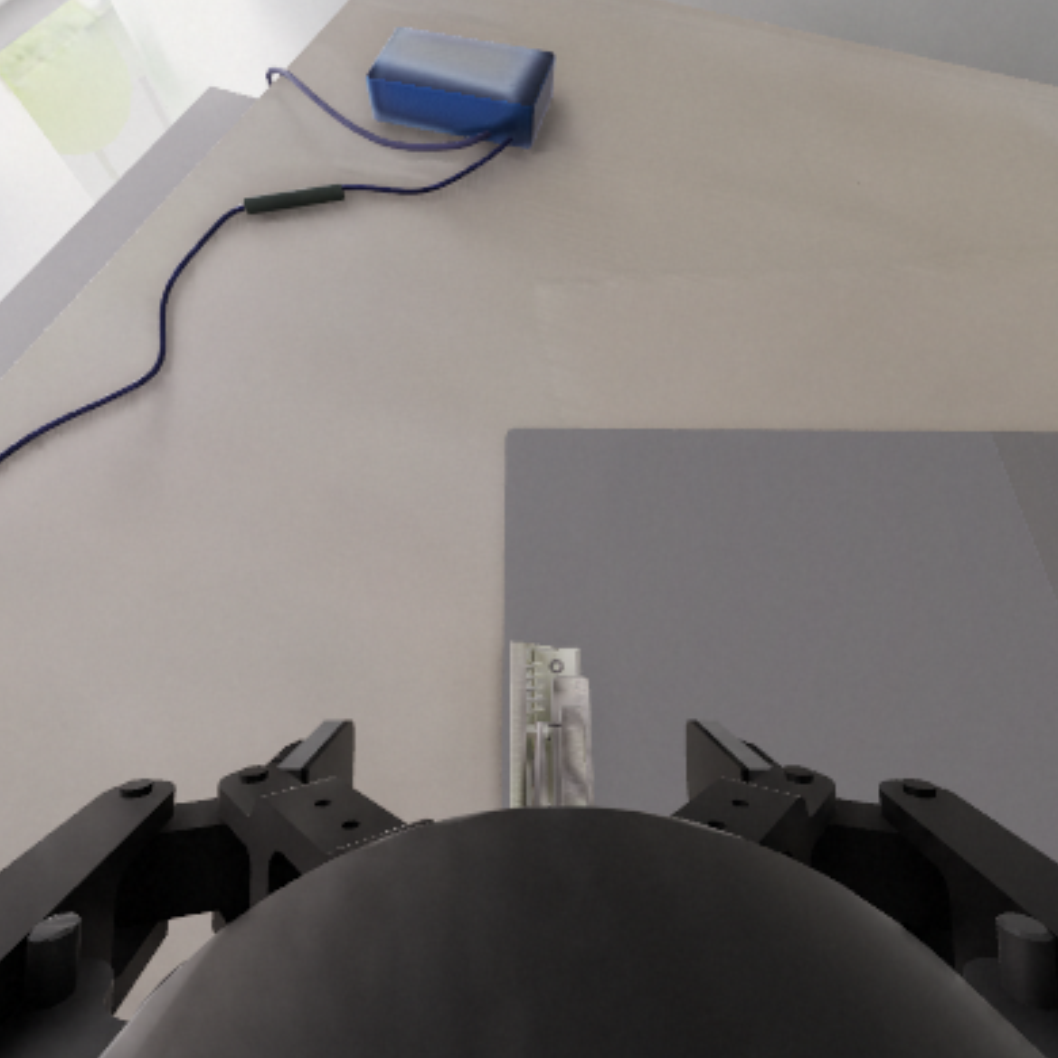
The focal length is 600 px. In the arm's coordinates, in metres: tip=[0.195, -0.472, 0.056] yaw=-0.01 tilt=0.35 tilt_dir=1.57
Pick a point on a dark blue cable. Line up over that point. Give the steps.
Dark blue cable: pixel (302, 196)
Where the gripper would land: (515, 757)
Offset right in the picture ≈ -0.124 m
Offset up in the picture ≈ 0.300 m
Picture right, in the arm's axes = (cos(yaw), sin(yaw)) = (cos(-0.01), sin(-0.01)) = (1.000, -0.010)
Picture up, in the arm's axes = (-sin(yaw), cos(yaw)) = (0.010, 1.000)
Move = offset right * picture right + offset up * picture up = -0.124 * (1.000, -0.010) + 0.300 * (0.010, 1.000) = (-0.121, 0.301) m
New position = tip + move = (0.195, -0.472) + (-0.121, 0.301) = (0.074, -0.171) m
Distance to move = sqrt((-0.121)^2 + 0.301^2) = 0.324 m
Already lined up (within 0.02 m)? 0.324 >= 0.02, so no
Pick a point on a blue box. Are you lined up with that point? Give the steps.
Blue box: pixel (402, 80)
Where the gripper would land: (515, 757)
Offset right in the picture ≈ -0.068 m
Offset up in the picture ≈ 0.375 m
Picture right, in the arm's axes = (cos(yaw), sin(yaw)) = (cos(-0.01), sin(-0.01)) = (1.000, -0.010)
Picture up, in the arm's axes = (-sin(yaw), cos(yaw)) = (0.010, 1.000)
Move = offset right * picture right + offset up * picture up = -0.068 * (1.000, -0.010) + 0.375 * (0.010, 1.000) = (-0.064, 0.376) m
New position = tip + move = (0.195, -0.472) + (-0.064, 0.376) = (0.131, -0.096) m
Distance to move = sqrt((-0.064)^2 + 0.376^2) = 0.381 m
Lined up (within 0.02 m)? 0.381 >= 0.02, so no
